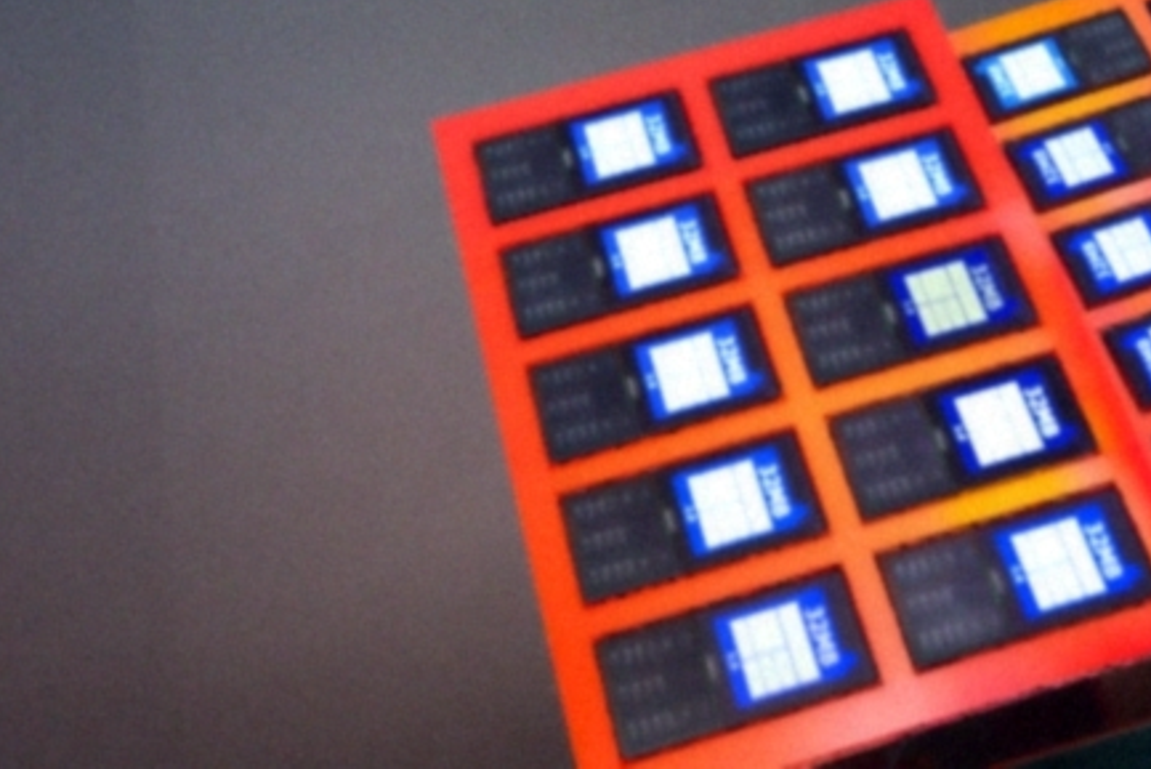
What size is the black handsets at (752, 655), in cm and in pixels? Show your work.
True size ≈ 13.4 cm
Endpoints: (606, 701), (863, 622)
Apparent size = √((863 − 606)² + (701 − 622)²) = 269 px
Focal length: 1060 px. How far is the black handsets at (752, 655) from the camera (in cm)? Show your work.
Distance from the camera = focal length × true size / apparent size = 1060 × 13.4 / 269 = 52.8 cm
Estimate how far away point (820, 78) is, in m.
0.66
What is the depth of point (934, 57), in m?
0.67
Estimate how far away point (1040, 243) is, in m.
0.61
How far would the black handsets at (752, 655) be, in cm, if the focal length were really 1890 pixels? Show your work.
Distance from the camera = focal length × true size / apparent size = 1890 × 13.4 / 269 = 94.1 cm
